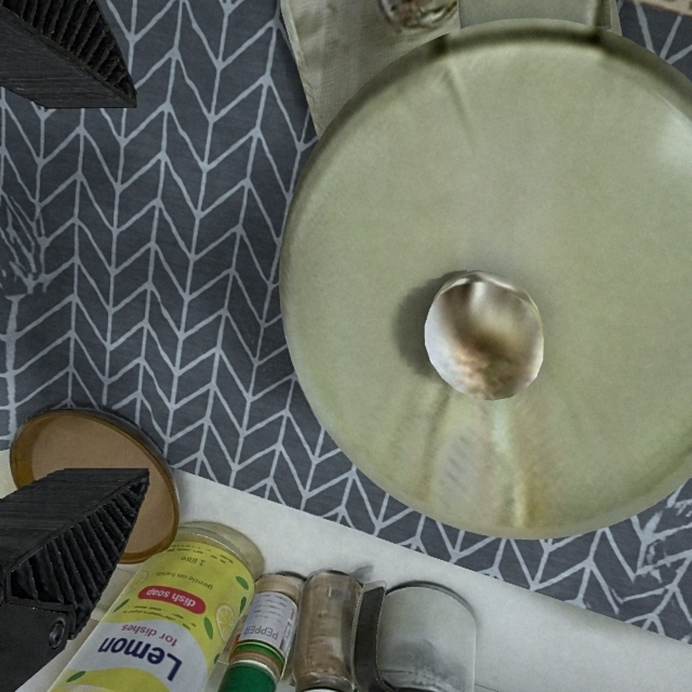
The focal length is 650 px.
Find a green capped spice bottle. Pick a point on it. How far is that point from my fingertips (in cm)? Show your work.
Where the fingertips would meet: pixel (127, 291), depth ≈ 19.4 cm
Green capped spice bottle: pixel (266, 631), depth ≈ 46.7 cm
Forward = object depth − fingertip depth = 46.7 − 19.4 = 27.3 cm
Right of the fingertips ≈ 0.8 cm
Down from the fingertips ≈ 22.1 cm
Distance = √(forward² + right² + down²) = √(27.3² + 0.8² + 22.1²) = 35.1 cm
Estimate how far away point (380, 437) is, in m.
0.192
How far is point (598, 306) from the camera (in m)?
0.161
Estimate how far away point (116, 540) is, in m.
0.164
